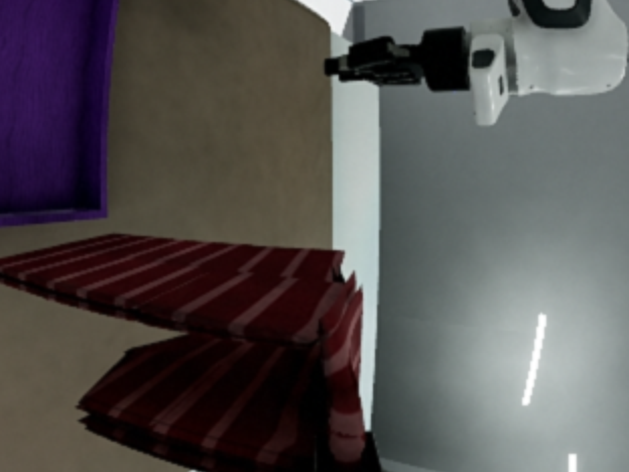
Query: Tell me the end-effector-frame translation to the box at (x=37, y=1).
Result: 0.288 m to the left, 0.285 m up, 0.181 m forward
